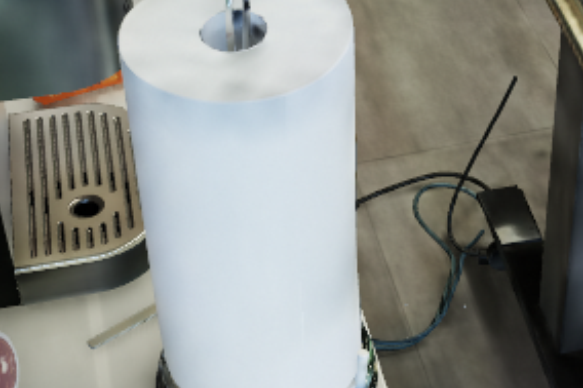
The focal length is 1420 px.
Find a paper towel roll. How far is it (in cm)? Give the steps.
Pixel: (255, 185)
Endpoints: (141, 209), (354, 178)
Apparent size = √((354 − 141)² + (209 − 178)²) = 215 px
True size ≈ 13.9 cm
Depth = focal length × true size / apparent size = 1420 × 13.9 / 215 = 91.8 cm
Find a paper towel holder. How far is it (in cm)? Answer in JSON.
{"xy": [370, 366], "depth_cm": 107.4}
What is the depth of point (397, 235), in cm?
246.6
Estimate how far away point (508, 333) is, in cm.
229.6
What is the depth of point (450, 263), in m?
2.416
